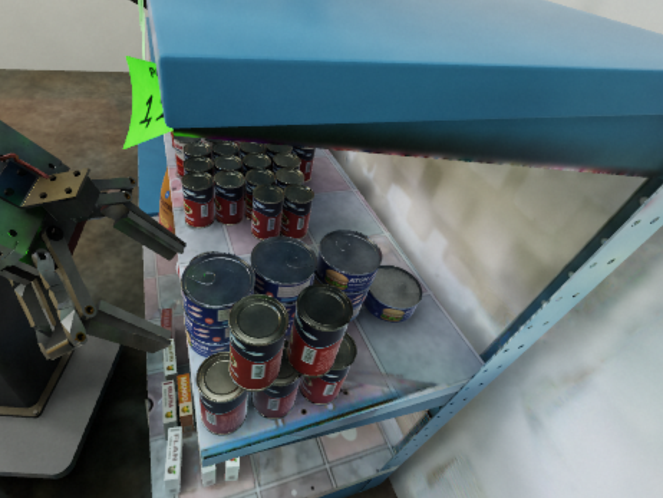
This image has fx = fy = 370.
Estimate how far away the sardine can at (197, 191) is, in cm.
65.6
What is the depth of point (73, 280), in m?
0.232
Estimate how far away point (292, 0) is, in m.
0.216
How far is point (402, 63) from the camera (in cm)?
15.0
